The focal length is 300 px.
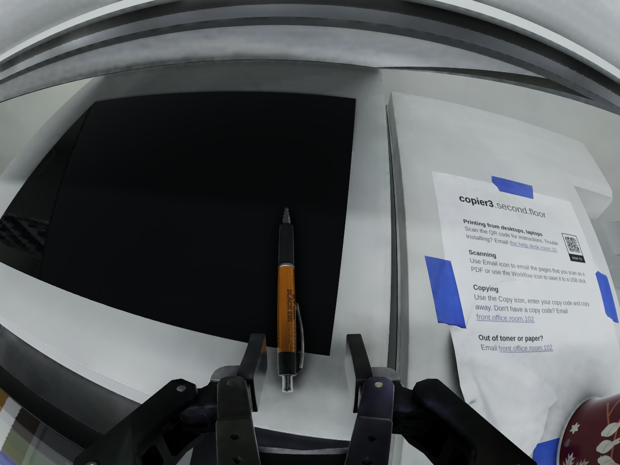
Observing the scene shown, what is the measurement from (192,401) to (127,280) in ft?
0.512

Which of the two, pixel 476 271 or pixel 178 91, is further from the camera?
pixel 178 91

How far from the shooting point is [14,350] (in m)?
0.181

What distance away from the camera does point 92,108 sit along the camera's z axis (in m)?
0.376

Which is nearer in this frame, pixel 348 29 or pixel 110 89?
pixel 348 29

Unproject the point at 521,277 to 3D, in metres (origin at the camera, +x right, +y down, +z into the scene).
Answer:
(0.195, 0.041, 0.227)

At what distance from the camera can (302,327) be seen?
0.607ft

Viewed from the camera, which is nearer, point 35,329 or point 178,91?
point 35,329

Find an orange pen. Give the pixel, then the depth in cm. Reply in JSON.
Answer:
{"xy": [288, 310], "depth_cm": 18.6}

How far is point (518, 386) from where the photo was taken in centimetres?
16.6

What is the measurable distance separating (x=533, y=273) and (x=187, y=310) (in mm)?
302

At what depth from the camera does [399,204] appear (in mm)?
295

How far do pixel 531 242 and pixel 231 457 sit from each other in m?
0.314

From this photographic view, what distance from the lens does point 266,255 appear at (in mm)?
222

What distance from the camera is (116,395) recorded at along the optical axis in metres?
0.176

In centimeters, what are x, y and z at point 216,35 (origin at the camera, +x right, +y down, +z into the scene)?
(-1.9, -4.1, 5.0)

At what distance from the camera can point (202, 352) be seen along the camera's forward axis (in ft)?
0.587

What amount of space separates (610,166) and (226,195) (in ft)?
3.408
